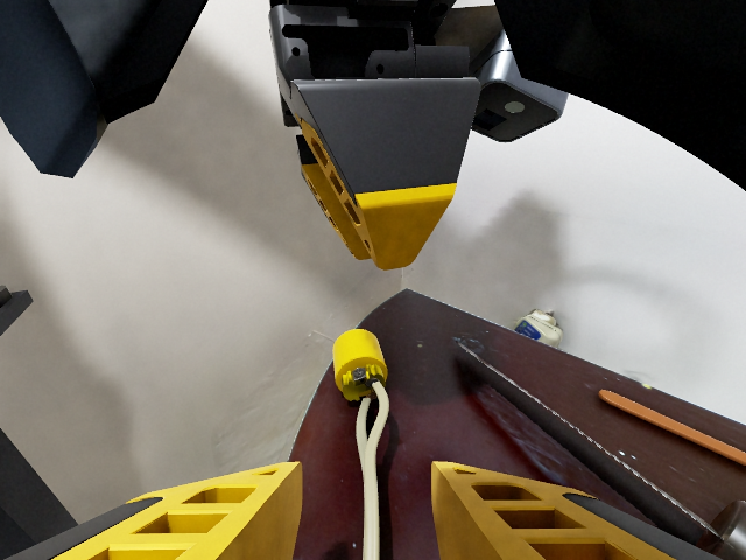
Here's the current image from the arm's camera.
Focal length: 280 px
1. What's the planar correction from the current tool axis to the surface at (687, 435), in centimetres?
16.6 to the right, 2.7 down
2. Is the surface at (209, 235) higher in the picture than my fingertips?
yes
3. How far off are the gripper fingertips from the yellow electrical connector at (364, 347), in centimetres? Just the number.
8.8
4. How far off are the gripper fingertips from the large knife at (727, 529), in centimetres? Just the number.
12.0
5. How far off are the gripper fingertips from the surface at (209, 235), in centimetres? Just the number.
44.7
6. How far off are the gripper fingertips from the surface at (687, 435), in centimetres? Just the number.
18.0
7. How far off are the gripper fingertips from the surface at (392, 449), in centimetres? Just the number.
7.0
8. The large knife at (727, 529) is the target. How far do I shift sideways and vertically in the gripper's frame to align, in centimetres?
11.7 to the right, 2.5 down
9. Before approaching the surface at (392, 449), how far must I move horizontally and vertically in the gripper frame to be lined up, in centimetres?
1.1 to the right, 3.1 down
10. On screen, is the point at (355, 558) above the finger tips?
no
